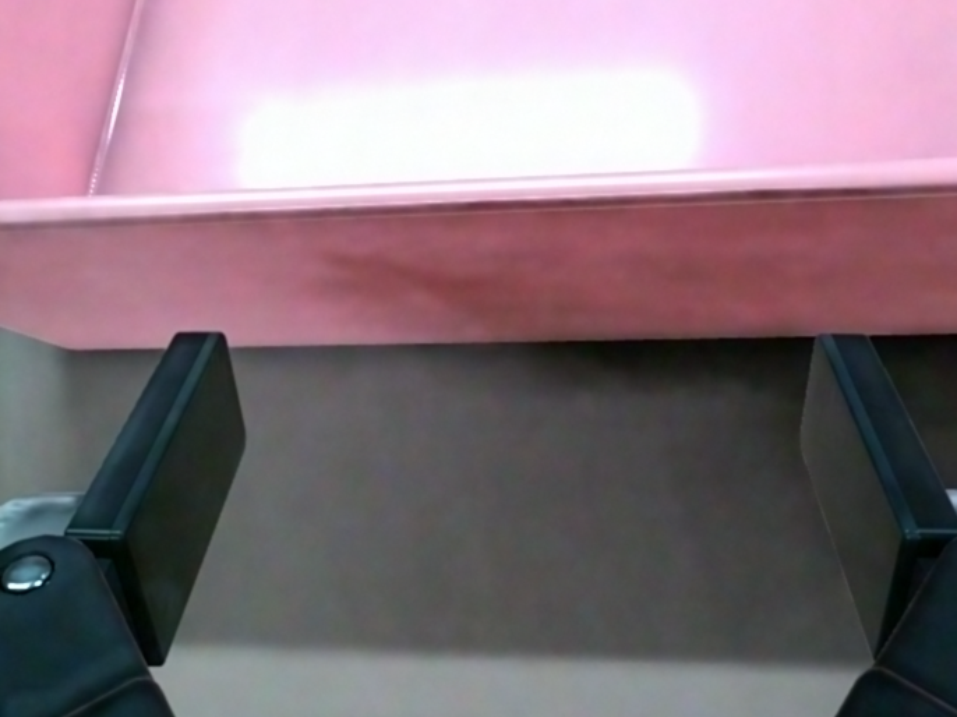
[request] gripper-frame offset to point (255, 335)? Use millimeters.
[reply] 68 to the left, 49 down, 69 forward
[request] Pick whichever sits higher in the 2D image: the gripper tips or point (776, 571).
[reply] the gripper tips
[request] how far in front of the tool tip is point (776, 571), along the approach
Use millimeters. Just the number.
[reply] 23
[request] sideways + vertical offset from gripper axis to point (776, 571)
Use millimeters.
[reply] 55 to the right, 79 down
